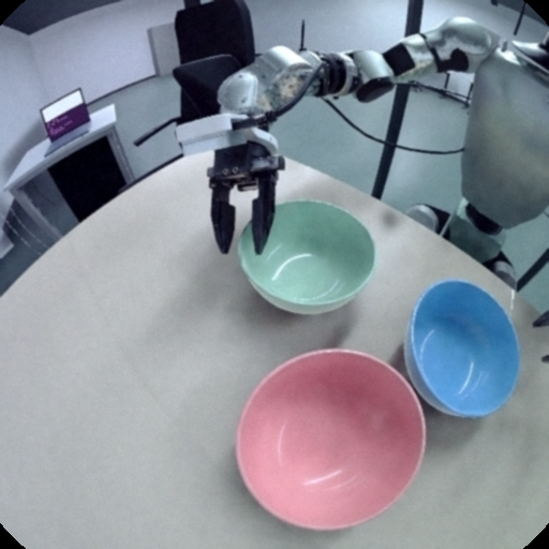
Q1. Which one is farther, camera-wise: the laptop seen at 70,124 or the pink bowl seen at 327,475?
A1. laptop

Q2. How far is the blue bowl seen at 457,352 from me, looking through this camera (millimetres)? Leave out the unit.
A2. 217

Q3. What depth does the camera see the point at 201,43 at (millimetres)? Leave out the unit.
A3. 741

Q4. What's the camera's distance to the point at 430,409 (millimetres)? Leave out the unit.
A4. 191

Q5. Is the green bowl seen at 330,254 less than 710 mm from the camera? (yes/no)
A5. Yes

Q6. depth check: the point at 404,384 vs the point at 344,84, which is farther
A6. point at 344,84

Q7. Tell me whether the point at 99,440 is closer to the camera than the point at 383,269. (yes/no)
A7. Yes

